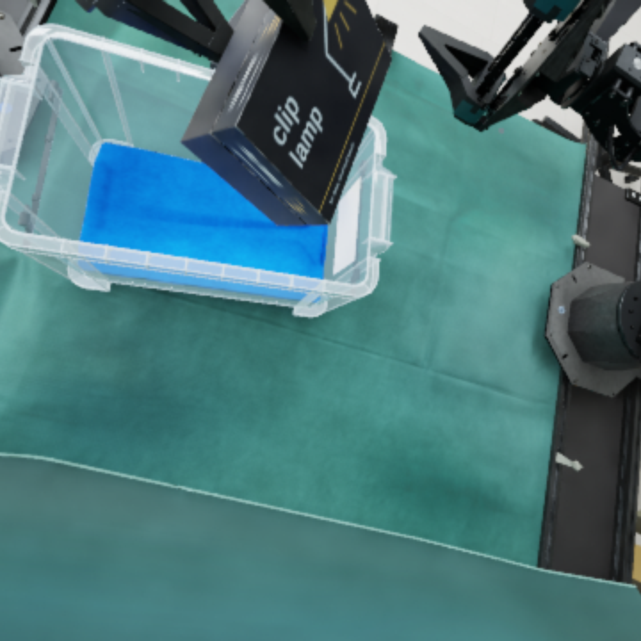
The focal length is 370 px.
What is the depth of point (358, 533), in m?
0.459
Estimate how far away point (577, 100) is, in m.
0.325
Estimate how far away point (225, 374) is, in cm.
45.1
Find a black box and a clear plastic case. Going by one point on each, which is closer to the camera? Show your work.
Black box: pixel (323, 88), depth ≈ 22.2 cm
Clear plastic case: pixel (132, 93), depth ≈ 34.8 cm
Depths: 22.2 < 34.8
Answer: black box
